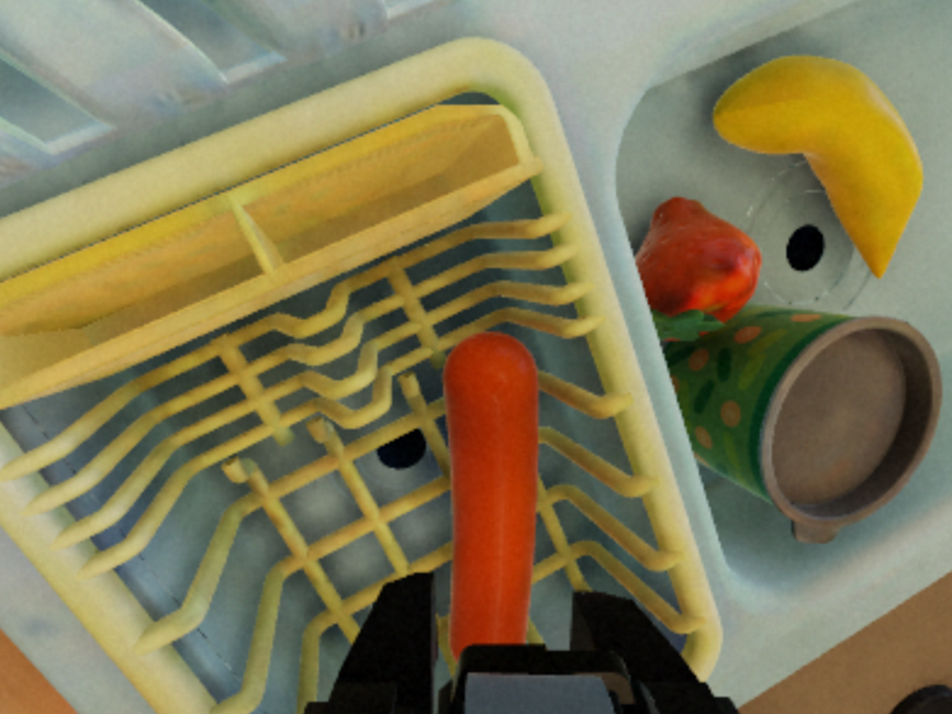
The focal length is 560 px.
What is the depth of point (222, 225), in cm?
10.6
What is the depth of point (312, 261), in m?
0.106
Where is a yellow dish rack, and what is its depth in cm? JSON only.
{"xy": [368, 186], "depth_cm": 12.6}
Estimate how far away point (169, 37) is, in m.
0.084
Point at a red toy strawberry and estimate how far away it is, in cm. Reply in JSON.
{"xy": [680, 276], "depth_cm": 15.6}
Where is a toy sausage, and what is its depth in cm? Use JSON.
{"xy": [500, 505], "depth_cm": 15.4}
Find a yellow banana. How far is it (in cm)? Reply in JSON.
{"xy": [787, 108], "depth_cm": 16.7}
